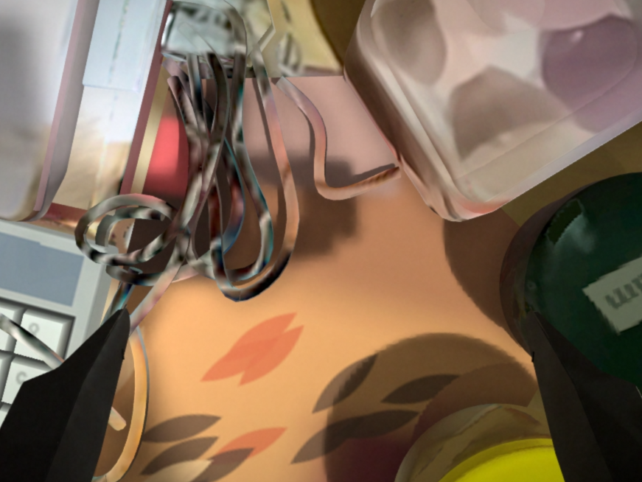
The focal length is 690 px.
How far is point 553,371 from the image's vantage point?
5.97 inches

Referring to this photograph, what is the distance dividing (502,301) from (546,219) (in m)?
0.053

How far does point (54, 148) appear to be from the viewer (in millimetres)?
250

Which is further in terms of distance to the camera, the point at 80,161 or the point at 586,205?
the point at 80,161

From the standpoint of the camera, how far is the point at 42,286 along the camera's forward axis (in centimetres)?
26.9

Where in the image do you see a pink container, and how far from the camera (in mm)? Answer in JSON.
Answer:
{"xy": [482, 131], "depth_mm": 255}

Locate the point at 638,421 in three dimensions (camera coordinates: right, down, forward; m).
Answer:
(0.060, 0.034, 0.130)

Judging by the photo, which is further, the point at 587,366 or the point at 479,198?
the point at 479,198

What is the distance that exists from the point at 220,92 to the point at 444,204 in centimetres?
9.5

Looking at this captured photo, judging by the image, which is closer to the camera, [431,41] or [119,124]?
[431,41]

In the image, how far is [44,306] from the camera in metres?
0.269

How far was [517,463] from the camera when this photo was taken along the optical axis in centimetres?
21.4

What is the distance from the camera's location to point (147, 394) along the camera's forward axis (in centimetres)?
28.0

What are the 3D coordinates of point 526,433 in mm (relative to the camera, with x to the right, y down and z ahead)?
(72, 68, 242)

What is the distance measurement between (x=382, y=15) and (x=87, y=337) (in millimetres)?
167

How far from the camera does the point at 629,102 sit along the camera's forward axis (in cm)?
24.8

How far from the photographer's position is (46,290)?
26.9 cm

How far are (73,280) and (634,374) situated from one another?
8.13 inches
